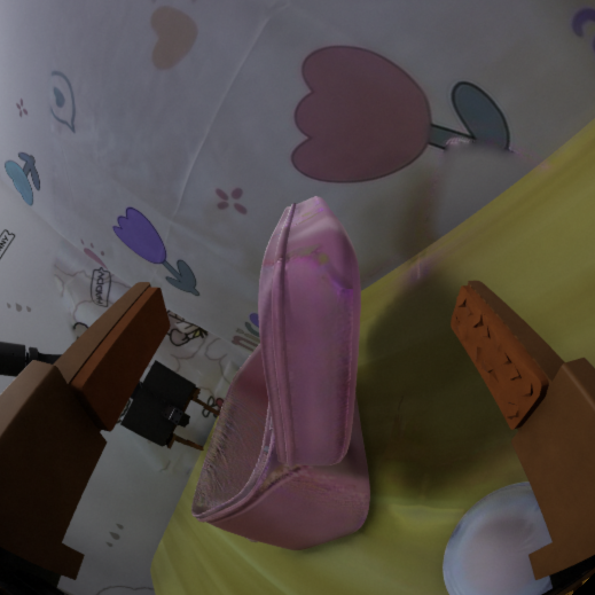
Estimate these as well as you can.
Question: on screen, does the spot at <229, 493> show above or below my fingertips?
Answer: The spot at <229, 493> appears below the fingertips in the photo.

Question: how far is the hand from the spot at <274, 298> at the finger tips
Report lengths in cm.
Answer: The straight-line distance between the gripper tips and the spot at <274, 298> is 2.2cm.

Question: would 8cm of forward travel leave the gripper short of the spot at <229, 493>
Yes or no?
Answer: no

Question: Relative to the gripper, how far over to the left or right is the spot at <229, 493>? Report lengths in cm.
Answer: The sideways correction needed to align the end effector with the spot at <229, 493> is 6.0cm left.

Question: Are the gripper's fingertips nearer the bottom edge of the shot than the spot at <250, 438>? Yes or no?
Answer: No.

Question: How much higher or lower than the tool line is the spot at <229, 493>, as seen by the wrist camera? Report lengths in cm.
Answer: To line the gripper up with the spot at <229, 493> in its own frame, it must move 23.4cm down.

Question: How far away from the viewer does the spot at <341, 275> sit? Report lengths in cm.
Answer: The spot at <341, 275> is at a depth of 8.7cm.

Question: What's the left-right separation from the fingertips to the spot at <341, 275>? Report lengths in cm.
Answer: With respect to the gripper tips, the lateral displacement of the spot at <341, 275> is 1.0cm right.

